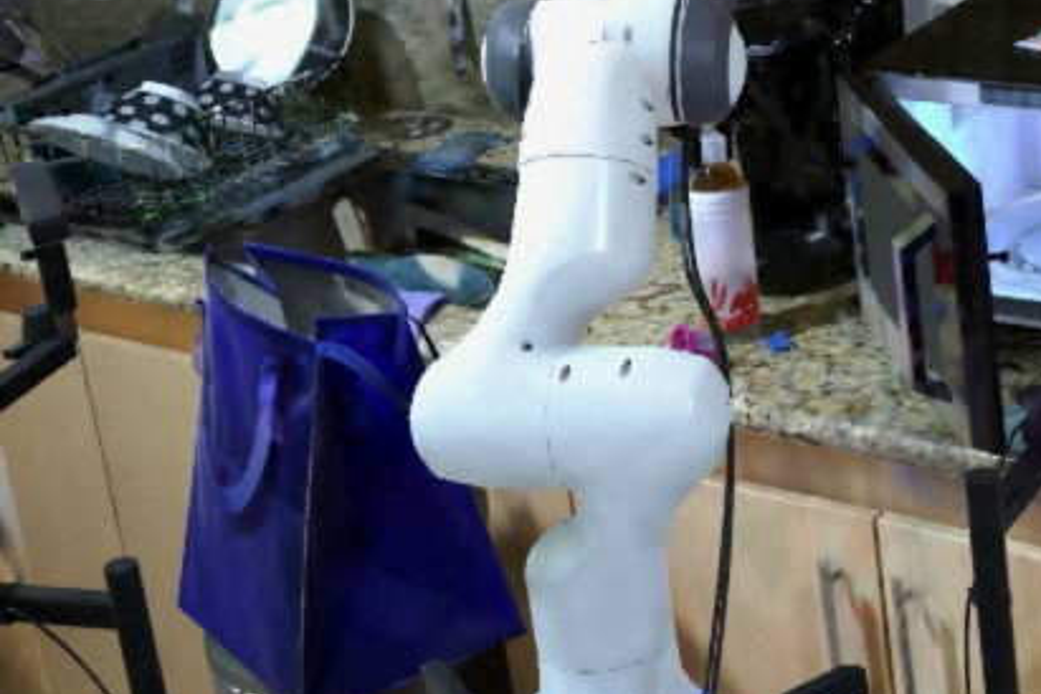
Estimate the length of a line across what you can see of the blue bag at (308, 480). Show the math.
Actual size ≈ 45.2 cm
Opposite edges: (242, 268), (375, 693)
Size in pixels = √((375 − 242)² + (693 − 268)²) = 445 px
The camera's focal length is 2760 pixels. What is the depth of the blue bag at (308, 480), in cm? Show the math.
Depth = focal length × actual size / size in pixels = 2760 × 45.2 / 445 = 280.3 cm
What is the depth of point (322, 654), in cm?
268.4
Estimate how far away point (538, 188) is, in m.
2.137
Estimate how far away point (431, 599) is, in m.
2.751
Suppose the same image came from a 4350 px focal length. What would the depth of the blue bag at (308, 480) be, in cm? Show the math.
Depth = focal length × actual size / size in pixels = 4350 × 45.2 / 445 = 441.8 cm
